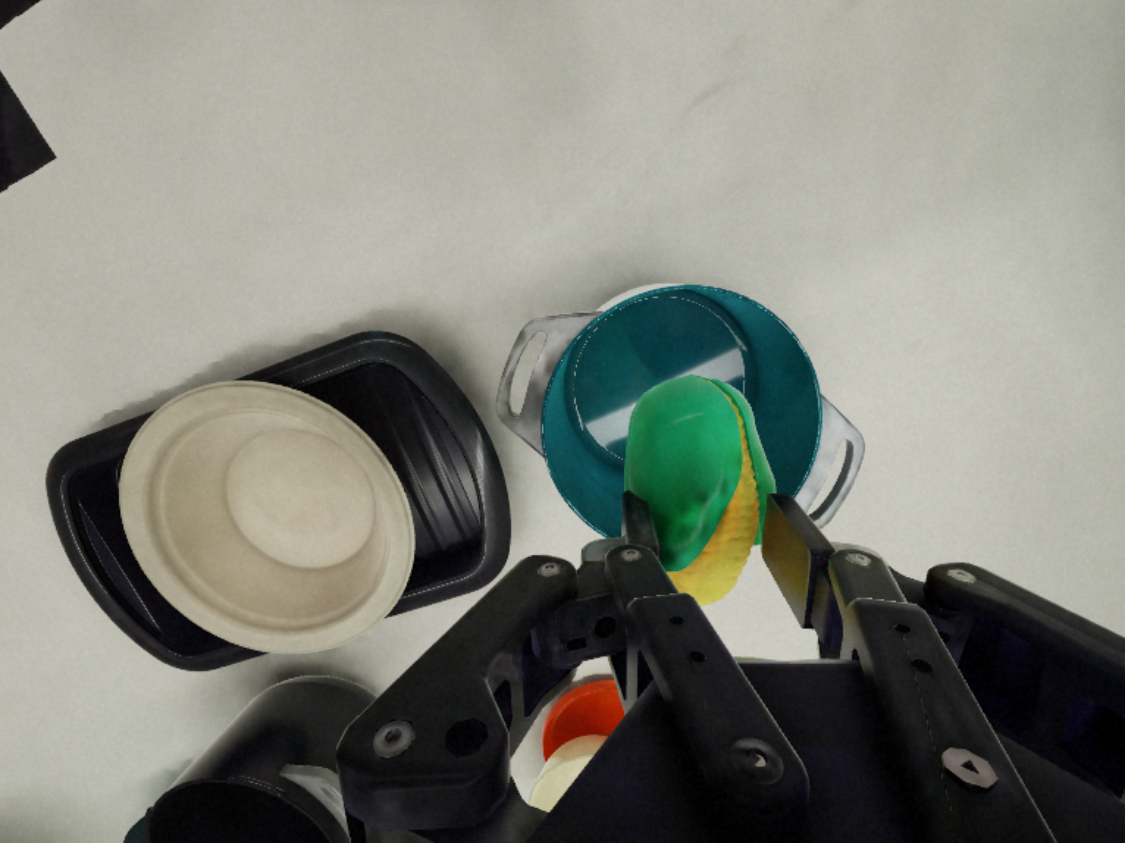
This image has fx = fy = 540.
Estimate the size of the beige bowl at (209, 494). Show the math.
Physical span ≈ 15.7 cm
Edges: (158, 408), (375, 625)
Span in pixels = √((375 − 158)² + (625 − 408)²) = 307 px
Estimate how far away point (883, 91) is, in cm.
25.0
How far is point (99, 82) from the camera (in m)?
0.27
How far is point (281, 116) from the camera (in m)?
0.27
